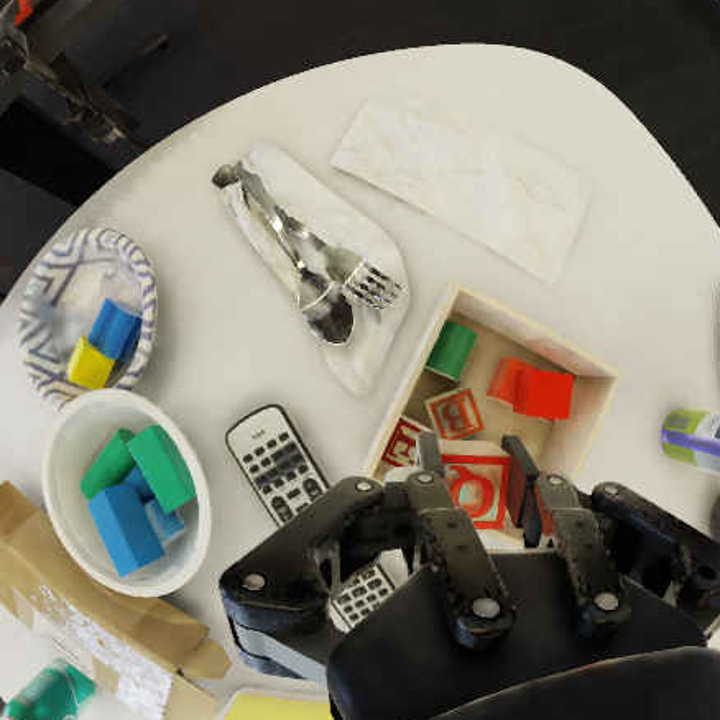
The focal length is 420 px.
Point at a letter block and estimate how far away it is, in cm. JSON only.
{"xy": [457, 403], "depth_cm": 27.7}
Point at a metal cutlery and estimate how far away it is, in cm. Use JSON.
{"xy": [334, 329], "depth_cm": 28.8}
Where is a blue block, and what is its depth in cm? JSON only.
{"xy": [133, 543], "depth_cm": 24.4}
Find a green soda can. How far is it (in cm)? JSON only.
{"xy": [27, 710], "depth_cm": 22.0}
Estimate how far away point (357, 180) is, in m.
0.293
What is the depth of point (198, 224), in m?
0.291
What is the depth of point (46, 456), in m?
0.244
